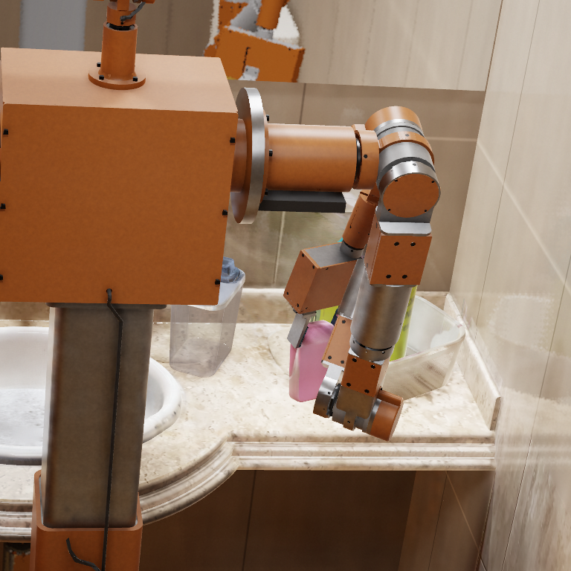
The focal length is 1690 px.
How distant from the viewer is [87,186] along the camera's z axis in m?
1.966

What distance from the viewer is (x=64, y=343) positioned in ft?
6.874

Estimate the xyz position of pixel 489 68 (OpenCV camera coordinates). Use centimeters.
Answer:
(34.1, -36.3, 281.7)

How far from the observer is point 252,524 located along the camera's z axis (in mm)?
3211

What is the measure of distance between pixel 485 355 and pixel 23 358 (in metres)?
0.775

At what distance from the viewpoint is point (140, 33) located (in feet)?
8.805

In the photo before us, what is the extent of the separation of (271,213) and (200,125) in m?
0.941

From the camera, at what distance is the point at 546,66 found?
8.366 feet

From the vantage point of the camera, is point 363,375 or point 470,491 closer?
point 363,375

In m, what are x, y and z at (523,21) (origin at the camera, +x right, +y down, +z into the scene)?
(0.374, -0.415, 2.661)

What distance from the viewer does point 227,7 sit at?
268.5 centimetres

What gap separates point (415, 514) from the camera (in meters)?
3.207

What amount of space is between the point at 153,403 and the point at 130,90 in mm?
898

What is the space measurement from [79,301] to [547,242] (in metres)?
0.812

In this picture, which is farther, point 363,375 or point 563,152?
point 563,152

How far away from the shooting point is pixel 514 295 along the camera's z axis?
8.780 ft
